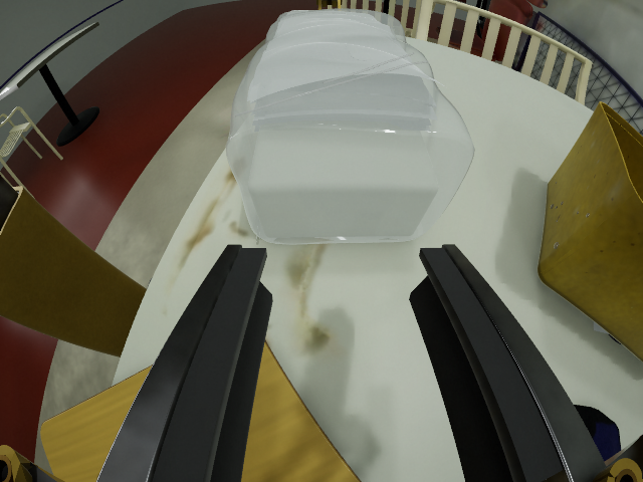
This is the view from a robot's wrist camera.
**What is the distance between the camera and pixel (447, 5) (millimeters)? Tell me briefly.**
From the lens, pixel (447, 5) is about 449 mm away.

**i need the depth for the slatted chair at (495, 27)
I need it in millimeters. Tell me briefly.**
From where the picture was taken, the slatted chair at (495, 27) is about 443 mm away.

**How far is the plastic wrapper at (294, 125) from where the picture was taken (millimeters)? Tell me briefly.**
The camera sees the plastic wrapper at (294, 125) at a depth of 91 mm.

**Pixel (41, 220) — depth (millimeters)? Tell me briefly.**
Measured from the camera, pixel (41, 220) is 230 mm away.

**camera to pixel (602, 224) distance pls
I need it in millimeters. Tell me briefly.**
The estimated depth of pixel (602, 224) from the camera is 93 mm.

